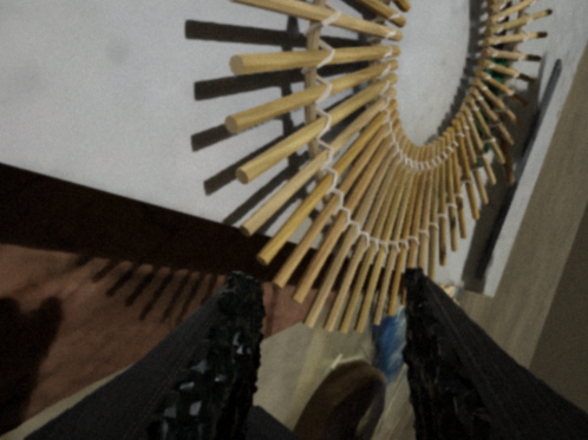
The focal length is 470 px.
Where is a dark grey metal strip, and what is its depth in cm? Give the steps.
Location: (490, 241)
Edge pixels: (477, 279), (561, 60)
Span in pixels = √((561 - 477)² + (279 - 60)²) = 235 px
Actual span ≈ 26.1 cm
Depth = focal length × actual span / span in pixels = 470 × 26.1 / 235 = 52.2 cm
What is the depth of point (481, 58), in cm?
31.7
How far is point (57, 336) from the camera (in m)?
0.301
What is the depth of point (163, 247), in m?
0.346
